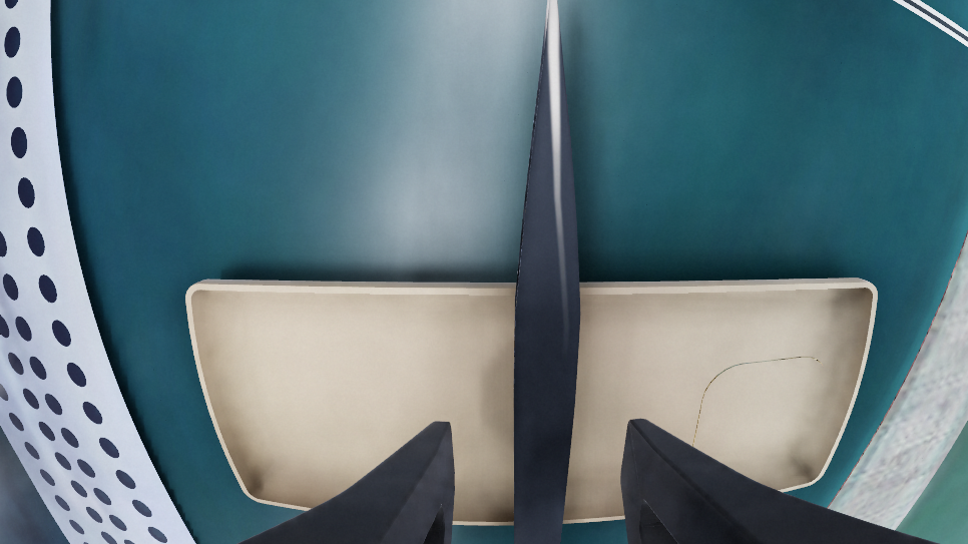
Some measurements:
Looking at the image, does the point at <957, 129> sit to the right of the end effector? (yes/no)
yes
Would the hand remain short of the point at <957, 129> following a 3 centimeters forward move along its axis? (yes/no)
no
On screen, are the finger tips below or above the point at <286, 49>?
below
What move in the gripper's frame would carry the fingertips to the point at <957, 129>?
9.5 centimeters right, 5.6 centimeters up, 1.8 centimeters forward
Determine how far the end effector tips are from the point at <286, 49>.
8.2 centimeters
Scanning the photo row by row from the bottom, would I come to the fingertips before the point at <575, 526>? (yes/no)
no
